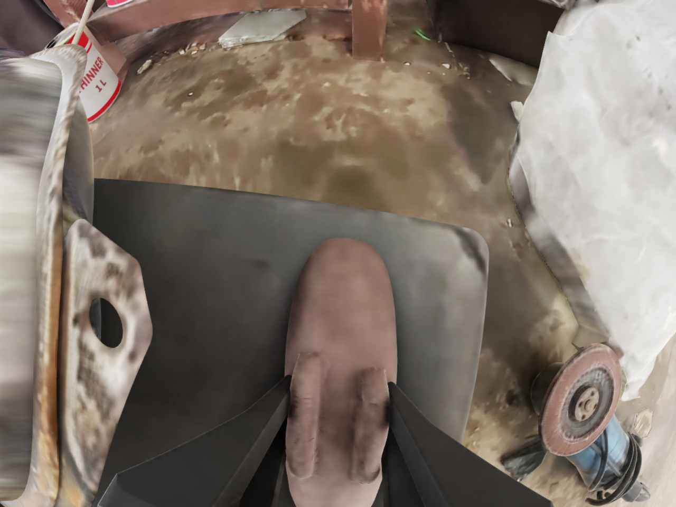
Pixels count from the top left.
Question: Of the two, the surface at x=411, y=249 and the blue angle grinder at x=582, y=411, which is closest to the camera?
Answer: The surface at x=411, y=249.

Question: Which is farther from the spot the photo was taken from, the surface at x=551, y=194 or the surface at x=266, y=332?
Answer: The surface at x=551, y=194.

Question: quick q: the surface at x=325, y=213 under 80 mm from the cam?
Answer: Nope.

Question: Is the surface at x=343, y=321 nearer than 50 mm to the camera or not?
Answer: Nope.

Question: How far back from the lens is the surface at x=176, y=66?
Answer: 388 mm.

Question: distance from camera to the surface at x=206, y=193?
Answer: 124 mm.

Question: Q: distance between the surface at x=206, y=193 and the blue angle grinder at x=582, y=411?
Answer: 324 mm.

